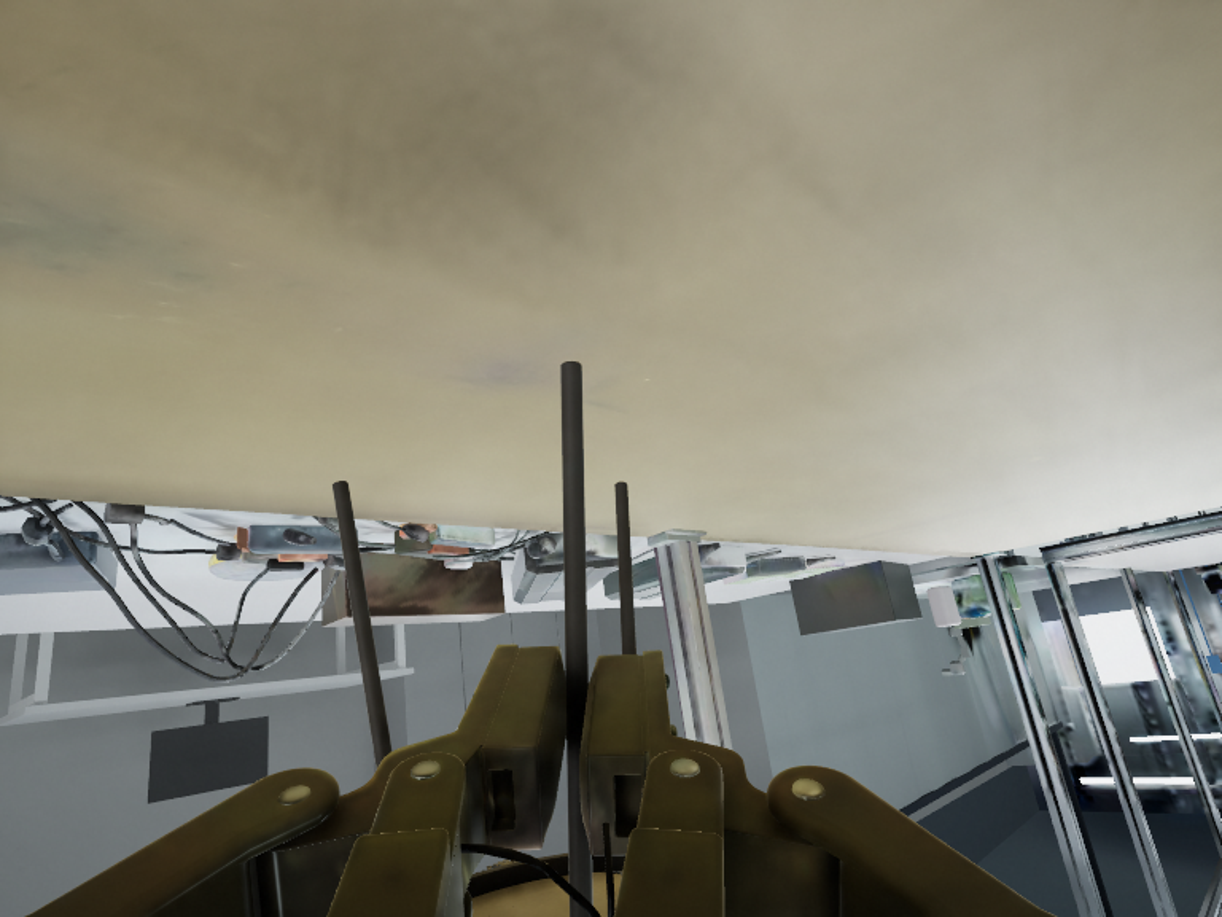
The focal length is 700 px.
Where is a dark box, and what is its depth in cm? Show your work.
Position in the image: (874, 586)
Edges: (794, 607), (914, 587)
Apparent size = √((914 - 794)² + (607 - 587)²) = 122 px
Physical size ≈ 30.9 cm
Depth = focal length × physical size / apparent size = 700 × 30.9 / 122 = 177.3 cm
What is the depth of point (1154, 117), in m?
0.253
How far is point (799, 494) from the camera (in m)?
0.779
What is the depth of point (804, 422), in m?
0.536
